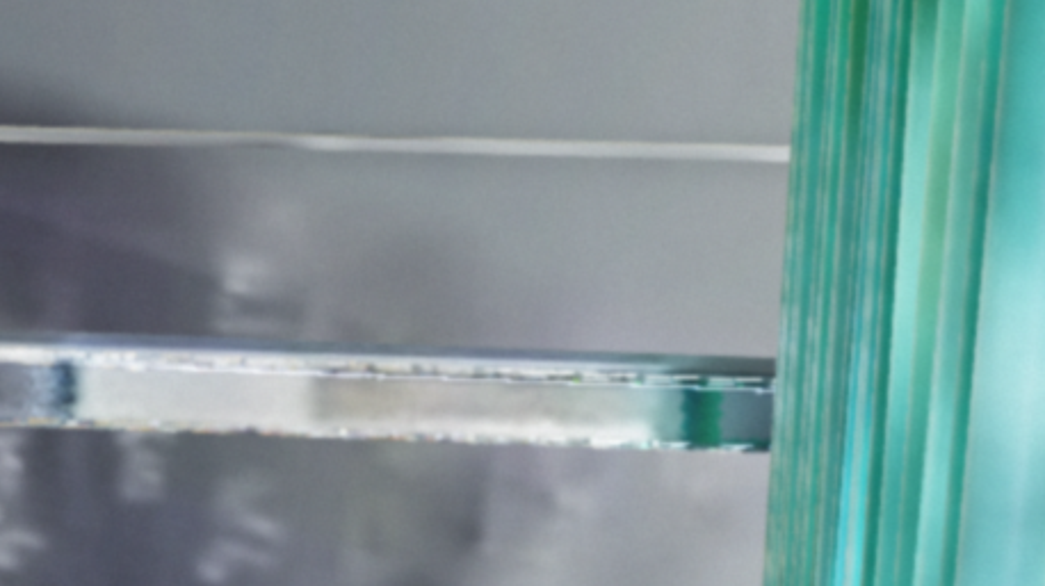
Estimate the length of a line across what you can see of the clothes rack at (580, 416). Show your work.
Actual span ≈ 3.0 cm
Opposite edges: (252, 435), (256, 340)
Span in the image = √((256 − 252)² + (435 − 340)²) = 95 px
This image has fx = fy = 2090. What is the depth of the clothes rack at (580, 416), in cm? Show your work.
Depth = focal length × actual span ÷ span in the image = 2090 × 3.0 ÷ 95 = 66.0 cm
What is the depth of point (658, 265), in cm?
161.0
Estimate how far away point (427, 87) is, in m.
1.526
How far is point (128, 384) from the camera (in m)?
0.637
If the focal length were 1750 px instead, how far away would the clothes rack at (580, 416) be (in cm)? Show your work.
Depth = focal length × actual span ÷ span in the image = 1750 × 3.0 ÷ 95 = 55.3 cm
